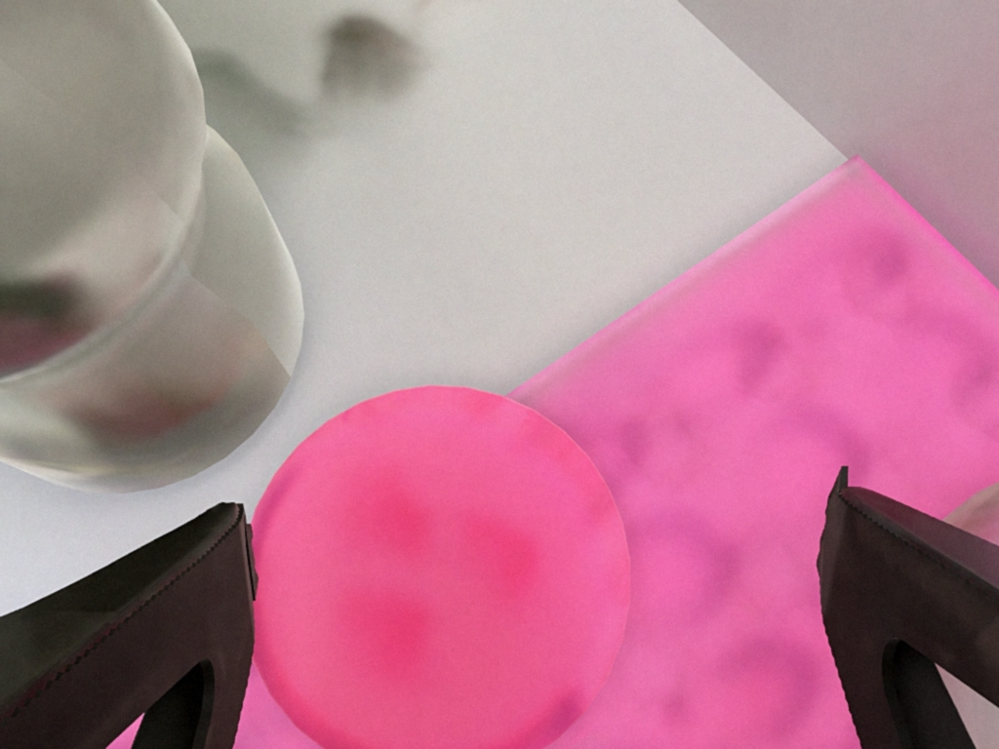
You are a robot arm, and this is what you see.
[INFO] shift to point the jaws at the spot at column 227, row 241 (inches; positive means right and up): (-1.6, 1.0)
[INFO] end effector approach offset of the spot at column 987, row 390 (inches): 1.8
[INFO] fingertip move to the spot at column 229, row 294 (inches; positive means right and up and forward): (-1.6, 0.8, 1.0)
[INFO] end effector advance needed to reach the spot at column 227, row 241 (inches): 1.1
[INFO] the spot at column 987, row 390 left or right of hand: right
